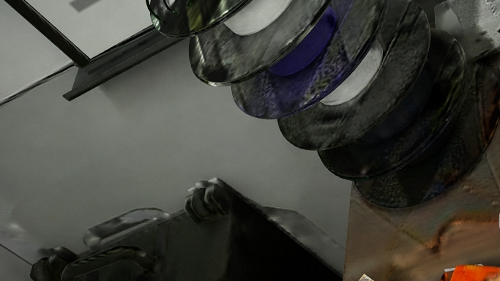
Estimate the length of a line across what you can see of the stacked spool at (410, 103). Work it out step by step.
True size ~ 18.6 cm
Edge pixels: (345, 176), (461, 49)
Apparent size = sqrt((461 - 345)**2 + (176 - 49)**2) = 172 px
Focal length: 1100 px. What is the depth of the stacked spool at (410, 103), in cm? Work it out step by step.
Depth = focal length * true size / apparent size = 1100 * 18.6 / 172 = 119.0 cm
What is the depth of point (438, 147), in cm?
122.5
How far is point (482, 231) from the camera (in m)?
1.117
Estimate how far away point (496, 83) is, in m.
1.226
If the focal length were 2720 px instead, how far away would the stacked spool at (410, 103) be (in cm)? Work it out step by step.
Depth = focal length * true size / apparent size = 2720 * 18.6 / 172 = 294.1 cm
